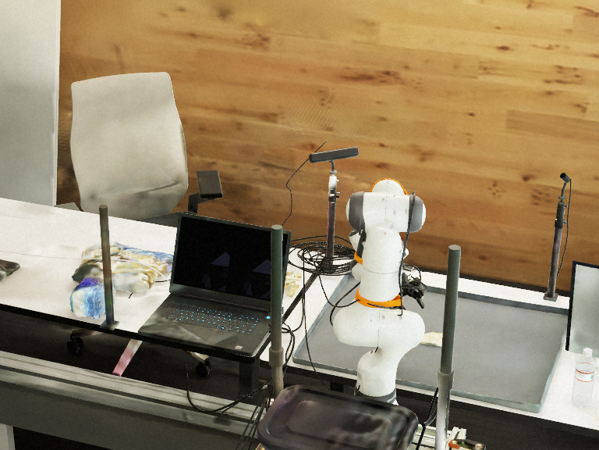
(1) At what distance from the camera does the lumpy packet located at (x=84, y=296) appear?
a. 651 centimetres
b. 438 centimetres
Solution: b. 438 centimetres
(2) Estimate the real-world distance between the black laptop located at (x=213, y=251) and the water bottle located at (x=586, y=378).
a. 981 centimetres
b. 503 centimetres
c. 132 centimetres
d. 258 centimetres
Solution: c. 132 centimetres
(3) Compare the spot at (x=466, y=15) with the spot at (x=64, y=374): which one is closer to the camera?
a. the spot at (x=64, y=374)
b. the spot at (x=466, y=15)
Solution: a. the spot at (x=64, y=374)
(4) Say which is more distant from the camera: the water bottle located at (x=586, y=378) or the spot at (x=536, y=37).
a. the spot at (x=536, y=37)
b. the water bottle located at (x=586, y=378)
Solution: a. the spot at (x=536, y=37)
(5) Estimate the distance from the camera to the spot at (x=326, y=375).
a. 417 centimetres
b. 153 centimetres
c. 252 centimetres
Solution: a. 417 centimetres
(6) the depth at the black laptop located at (x=213, y=251)?
a. 128 centimetres
b. 240 centimetres
c. 449 centimetres
Solution: c. 449 centimetres
(7) Need the camera-distance difference: the spot at (x=451, y=187) minus the spot at (x=579, y=333).
a. 207 centimetres
b. 116 centimetres
Solution: a. 207 centimetres
(8) At what distance from the camera does the spot at (x=237, y=253) appear?
a. 651 centimetres
b. 446 centimetres
Solution: b. 446 centimetres
